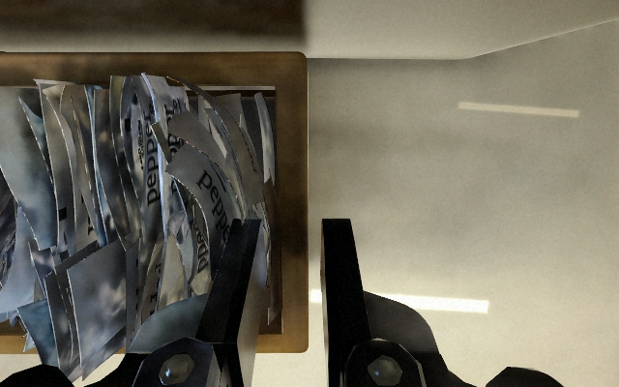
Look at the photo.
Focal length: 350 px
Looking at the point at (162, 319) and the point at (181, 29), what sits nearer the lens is the point at (162, 319).
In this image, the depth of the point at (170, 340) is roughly 2.5 inches.
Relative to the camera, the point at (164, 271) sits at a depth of 3.6 inches.
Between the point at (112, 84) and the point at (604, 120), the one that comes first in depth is the point at (112, 84).
